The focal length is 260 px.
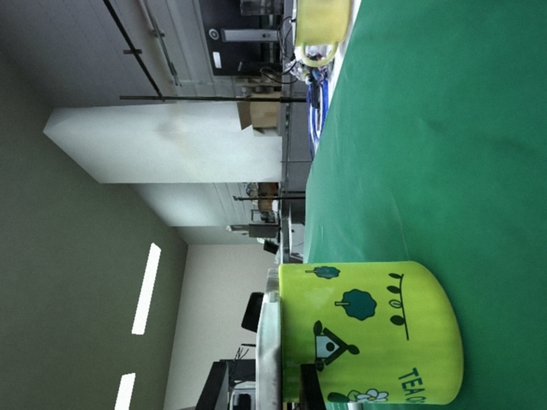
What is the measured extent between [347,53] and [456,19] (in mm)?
230

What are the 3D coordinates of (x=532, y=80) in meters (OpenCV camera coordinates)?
(0.097, -0.047, 0.098)

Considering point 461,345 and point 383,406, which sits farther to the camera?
point 383,406

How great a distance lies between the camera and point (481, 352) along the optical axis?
0.410 feet

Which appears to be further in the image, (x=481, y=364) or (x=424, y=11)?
(x=424, y=11)

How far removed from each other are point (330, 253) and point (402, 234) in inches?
10.60

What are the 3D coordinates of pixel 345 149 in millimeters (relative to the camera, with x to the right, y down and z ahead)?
(98, -77, 358)

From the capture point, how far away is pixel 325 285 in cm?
15.6

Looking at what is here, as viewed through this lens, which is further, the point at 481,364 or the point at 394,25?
the point at 394,25

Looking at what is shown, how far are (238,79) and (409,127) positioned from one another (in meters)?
1.86

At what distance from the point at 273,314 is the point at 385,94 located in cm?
20.4

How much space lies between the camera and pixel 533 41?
98 mm

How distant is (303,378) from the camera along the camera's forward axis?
0.361 ft

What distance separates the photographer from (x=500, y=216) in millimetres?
113

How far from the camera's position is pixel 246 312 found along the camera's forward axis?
1540 mm

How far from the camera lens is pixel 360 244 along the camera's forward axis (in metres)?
0.30

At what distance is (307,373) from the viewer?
0.11 meters
